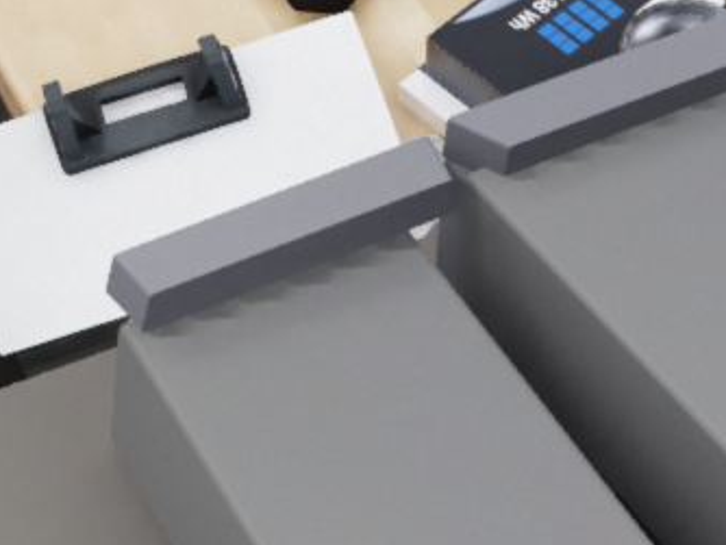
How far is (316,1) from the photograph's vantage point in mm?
3481

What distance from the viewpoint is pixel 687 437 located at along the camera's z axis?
2031 millimetres

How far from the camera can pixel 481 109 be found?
6.980 ft

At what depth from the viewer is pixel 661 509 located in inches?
82.07

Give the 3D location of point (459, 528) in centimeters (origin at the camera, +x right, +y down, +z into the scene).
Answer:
(3.9, 10.3, 200.7)

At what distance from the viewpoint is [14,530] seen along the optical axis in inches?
84.28

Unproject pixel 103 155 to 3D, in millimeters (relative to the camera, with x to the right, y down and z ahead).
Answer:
(-177, -80, 3392)

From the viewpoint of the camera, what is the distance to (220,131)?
339.8 centimetres

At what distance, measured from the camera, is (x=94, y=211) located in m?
3.373

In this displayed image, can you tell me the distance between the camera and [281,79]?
341.8 centimetres

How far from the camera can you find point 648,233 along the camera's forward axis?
2.092m

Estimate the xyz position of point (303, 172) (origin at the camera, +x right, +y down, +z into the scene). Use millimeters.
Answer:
(-40, -68, 3361)

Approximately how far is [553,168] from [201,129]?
4.215 feet
